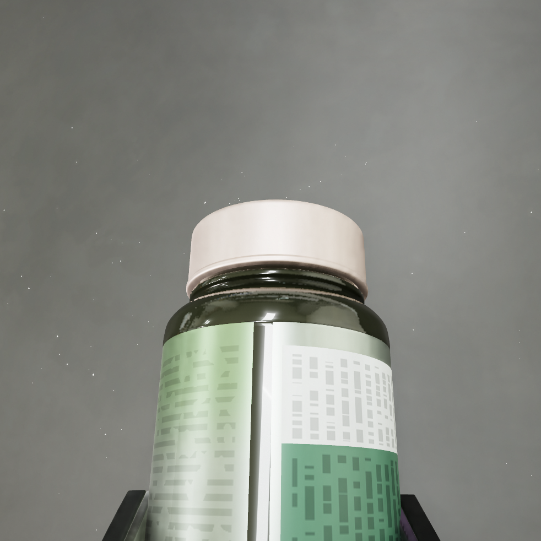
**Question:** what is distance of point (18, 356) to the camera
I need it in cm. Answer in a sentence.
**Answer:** Point (18, 356) lies at roughly 28.2 centimetres from the camera.

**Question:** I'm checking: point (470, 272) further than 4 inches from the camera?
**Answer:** yes

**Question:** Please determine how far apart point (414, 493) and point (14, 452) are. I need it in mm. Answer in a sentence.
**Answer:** A string stretched from point (414, 493) to point (14, 452) would measure 194 millimetres.

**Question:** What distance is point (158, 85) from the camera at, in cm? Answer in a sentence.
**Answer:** The distance from the camera to point (158, 85) is 30.5 centimetres.

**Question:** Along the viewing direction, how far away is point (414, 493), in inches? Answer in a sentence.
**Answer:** In camera coordinates, point (414, 493) has a depth of 9.3 inches.

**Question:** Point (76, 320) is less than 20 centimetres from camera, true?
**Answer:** no

